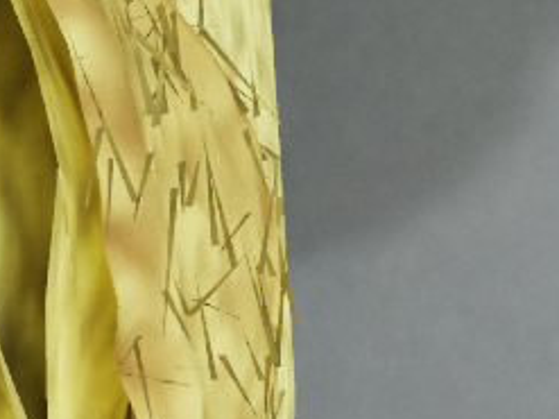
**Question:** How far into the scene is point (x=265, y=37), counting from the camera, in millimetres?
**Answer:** 153mm.

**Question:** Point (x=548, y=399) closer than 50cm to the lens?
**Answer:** Yes.

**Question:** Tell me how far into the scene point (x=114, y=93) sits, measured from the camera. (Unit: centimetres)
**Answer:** 9.1cm.

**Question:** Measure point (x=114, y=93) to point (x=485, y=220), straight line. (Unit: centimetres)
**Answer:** 24.3cm.

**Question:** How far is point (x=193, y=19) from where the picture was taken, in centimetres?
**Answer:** 12.7cm.

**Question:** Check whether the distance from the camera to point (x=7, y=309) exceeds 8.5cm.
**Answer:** Yes.

